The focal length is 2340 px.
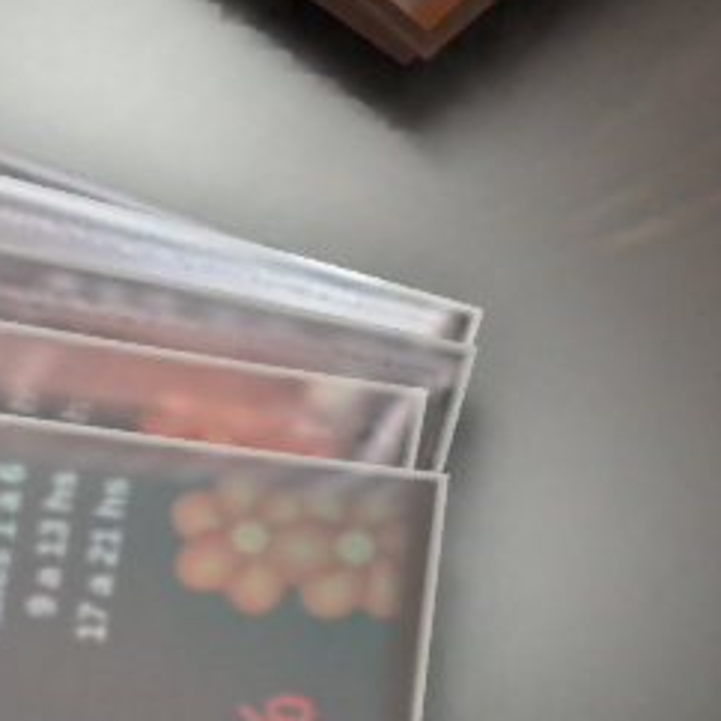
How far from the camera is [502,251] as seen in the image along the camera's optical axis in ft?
0.798

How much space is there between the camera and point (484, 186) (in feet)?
0.804

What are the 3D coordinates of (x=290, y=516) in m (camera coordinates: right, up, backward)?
(-0.007, -0.015, -0.224)

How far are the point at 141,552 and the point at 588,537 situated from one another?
0.149 ft

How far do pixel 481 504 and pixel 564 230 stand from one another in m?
0.031

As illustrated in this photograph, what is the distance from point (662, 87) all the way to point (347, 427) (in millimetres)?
54

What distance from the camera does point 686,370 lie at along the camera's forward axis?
24.1cm

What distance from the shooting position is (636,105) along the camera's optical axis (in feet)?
0.816

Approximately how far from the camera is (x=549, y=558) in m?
0.234

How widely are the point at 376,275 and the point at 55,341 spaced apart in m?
0.035

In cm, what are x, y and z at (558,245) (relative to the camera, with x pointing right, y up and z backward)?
(2.1, 1.2, -24.4)

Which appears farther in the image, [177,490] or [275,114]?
[275,114]

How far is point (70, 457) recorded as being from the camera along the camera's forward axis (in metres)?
0.225

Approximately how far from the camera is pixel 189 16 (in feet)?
0.815

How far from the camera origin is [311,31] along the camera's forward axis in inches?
9.80

